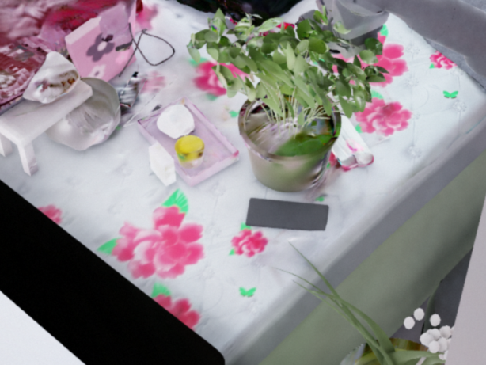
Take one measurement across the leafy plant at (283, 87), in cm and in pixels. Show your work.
Real size ≈ 36.1 cm
Edges: (199, 31), (341, 126)
Size in pixels = √((341 - 199)² + (126 - 31)²) = 171 px
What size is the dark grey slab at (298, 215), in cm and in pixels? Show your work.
Real size ≈ 16.6 cm
Edges: (247, 211), (327, 218)
Size in pixels = √((327 - 247)² + (218 - 211)²) = 80 px
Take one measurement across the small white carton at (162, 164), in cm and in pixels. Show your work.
Real size ≈ 8.9 cm
Edges: (148, 148), (175, 179)
Size in pixels = √((175 - 148)² + (179 - 148)²) = 41 px
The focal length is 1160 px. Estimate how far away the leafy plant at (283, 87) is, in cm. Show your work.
Distance = focal length × real size / size in pixels = 1160 × 36.1 / 171 = 244.9 cm
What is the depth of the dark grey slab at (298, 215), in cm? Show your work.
Distance = focal length × real size / size in pixels = 1160 × 16.6 / 80 = 240.7 cm
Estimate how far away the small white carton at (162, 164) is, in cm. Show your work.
Distance = focal length × real size / size in pixels = 1160 × 8.9 / 41 = 251.8 cm
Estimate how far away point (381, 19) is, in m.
2.206
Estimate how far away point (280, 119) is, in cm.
241.9
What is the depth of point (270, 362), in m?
2.496
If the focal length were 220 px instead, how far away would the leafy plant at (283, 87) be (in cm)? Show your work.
Distance = focal length × real size / size in pixels = 220 × 36.1 / 171 = 46.4 cm
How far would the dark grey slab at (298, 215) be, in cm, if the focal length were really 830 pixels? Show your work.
Distance = focal length × real size / size in pixels = 830 × 16.6 / 80 = 172.2 cm
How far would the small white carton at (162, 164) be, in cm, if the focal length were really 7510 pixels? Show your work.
Distance = focal length × real size / size in pixels = 7510 × 8.9 / 41 = 1630.2 cm
